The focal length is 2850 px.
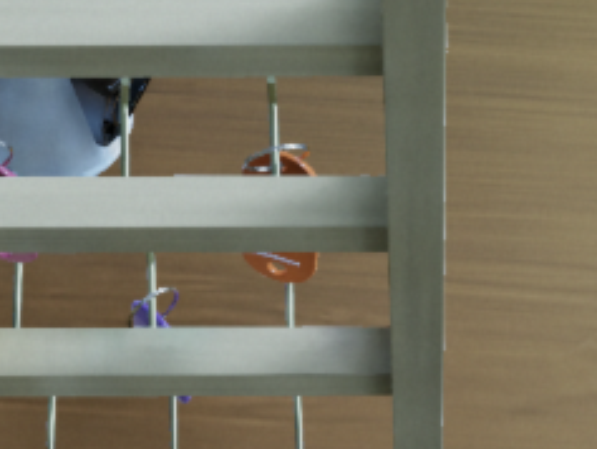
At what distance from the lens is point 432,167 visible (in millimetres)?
685

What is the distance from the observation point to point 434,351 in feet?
2.537

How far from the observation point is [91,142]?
3.658ft

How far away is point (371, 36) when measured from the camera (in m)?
0.656

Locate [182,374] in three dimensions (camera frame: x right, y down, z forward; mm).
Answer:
(-33, 42, 811)

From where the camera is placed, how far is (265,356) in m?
0.813

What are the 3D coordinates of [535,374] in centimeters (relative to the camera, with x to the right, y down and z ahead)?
(9.3, 5.9, 112.1)

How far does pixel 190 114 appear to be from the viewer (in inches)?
46.59

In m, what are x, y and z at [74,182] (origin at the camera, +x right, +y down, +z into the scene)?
(-0.058, -0.011, 0.741)

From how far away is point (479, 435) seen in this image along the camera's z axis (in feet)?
3.640

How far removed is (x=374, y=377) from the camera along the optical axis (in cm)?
81.0

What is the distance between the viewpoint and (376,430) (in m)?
1.112
